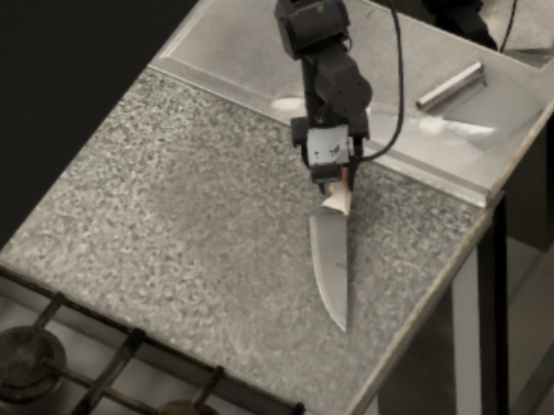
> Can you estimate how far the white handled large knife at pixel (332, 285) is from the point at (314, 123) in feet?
0.7
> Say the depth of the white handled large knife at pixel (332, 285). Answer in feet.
12.8
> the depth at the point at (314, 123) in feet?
12.8
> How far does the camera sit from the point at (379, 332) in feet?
12.6
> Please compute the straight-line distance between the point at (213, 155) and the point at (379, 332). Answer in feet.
1.2
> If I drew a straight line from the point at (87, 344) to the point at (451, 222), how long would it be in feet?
1.7
